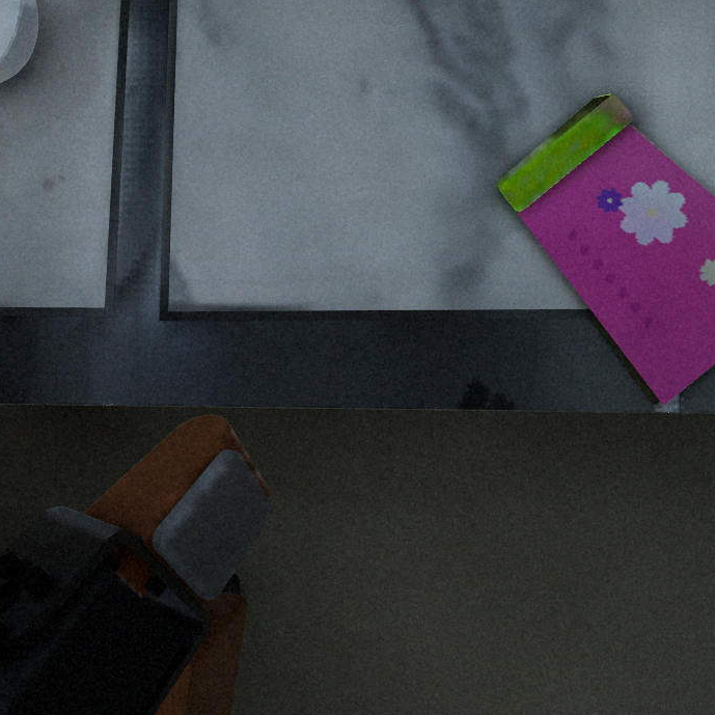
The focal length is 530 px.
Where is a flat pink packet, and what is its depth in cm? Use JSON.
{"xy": [663, 224], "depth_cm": 38.9}
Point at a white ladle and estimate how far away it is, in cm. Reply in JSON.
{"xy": [1, 16], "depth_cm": 43.7}
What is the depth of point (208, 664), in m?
0.484
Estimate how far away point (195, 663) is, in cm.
45.1
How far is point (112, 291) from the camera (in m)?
0.419
